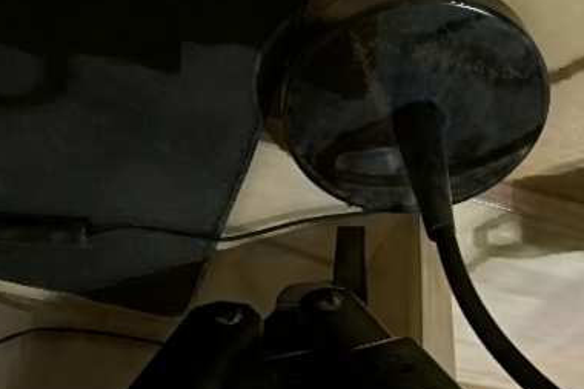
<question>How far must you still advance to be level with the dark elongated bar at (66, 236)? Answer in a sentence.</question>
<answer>The forward distance from the fingertips along the gripper's axis to the dark elongated bar at (66, 236) is 17.5 cm.</answer>
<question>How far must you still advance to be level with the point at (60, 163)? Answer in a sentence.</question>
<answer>The forward distance from the fingertips along the gripper's axis to the point at (60, 163) is 14.9 cm.</answer>
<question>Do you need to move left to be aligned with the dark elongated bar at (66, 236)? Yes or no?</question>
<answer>yes</answer>
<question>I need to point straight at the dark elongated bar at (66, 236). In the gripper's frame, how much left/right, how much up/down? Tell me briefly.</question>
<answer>Go 20.3 cm to the left and 7.6 cm down.</answer>
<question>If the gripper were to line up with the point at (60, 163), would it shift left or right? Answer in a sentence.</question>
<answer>Relative to my fingers, the point at (60, 163) is on my left.</answer>
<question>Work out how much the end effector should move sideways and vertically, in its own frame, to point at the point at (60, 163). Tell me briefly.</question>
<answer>You'd move 18.8 cm to the left and 2.3 cm down.</answer>
